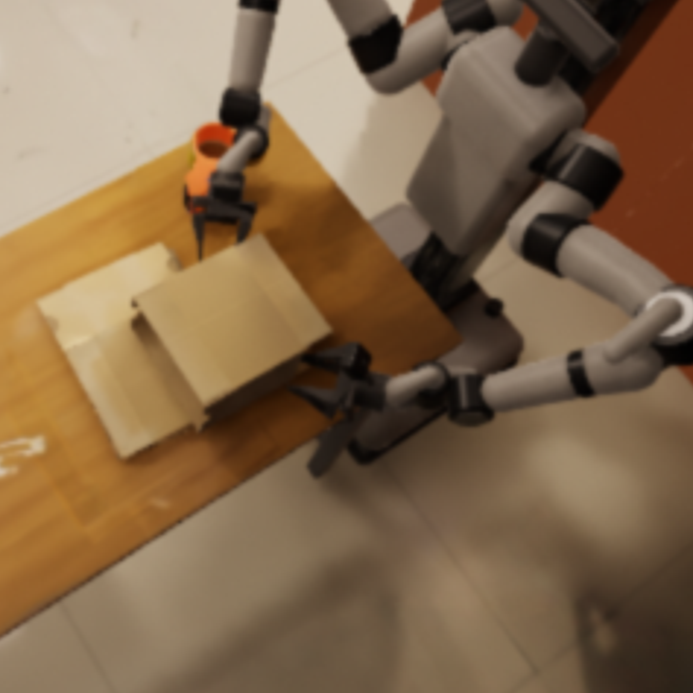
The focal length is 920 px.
Pixel (597, 390) has a depth from the camera of 125cm.
Between pixel (597, 390) and the cardboard box at (247, 340), the distance is 47cm.
The camera sees the cardboard box at (247, 340) at a depth of 133cm.
From where the picture was taken, pixel (442, 211) is about 166cm away.
The distance between the lens and pixel (483, 54) is 138cm.
The camera sees pixel (559, 381) at a depth of 126cm.
